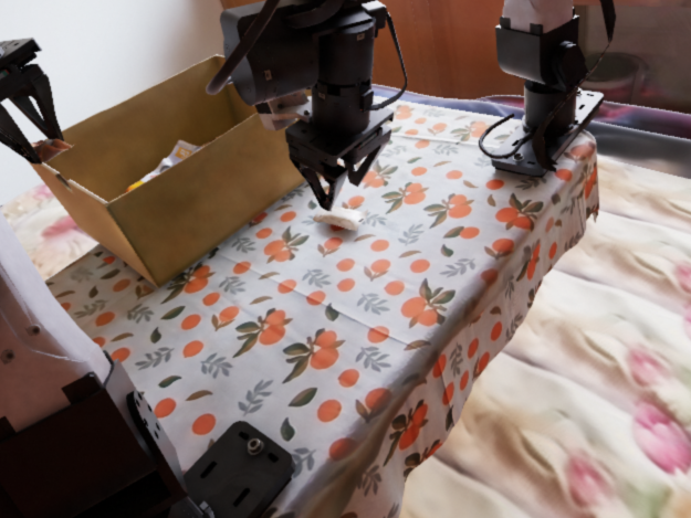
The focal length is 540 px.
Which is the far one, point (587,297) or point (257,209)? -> It's point (587,297).
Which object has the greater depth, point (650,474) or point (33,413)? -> Probably point (650,474).
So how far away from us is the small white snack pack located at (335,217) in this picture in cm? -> 64.6 cm or so.
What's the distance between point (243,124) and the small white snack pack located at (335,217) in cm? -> About 15.3 cm.
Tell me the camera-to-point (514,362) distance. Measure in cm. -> I'd estimate 76.9 cm.
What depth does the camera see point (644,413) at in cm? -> Close to 66.5 cm.
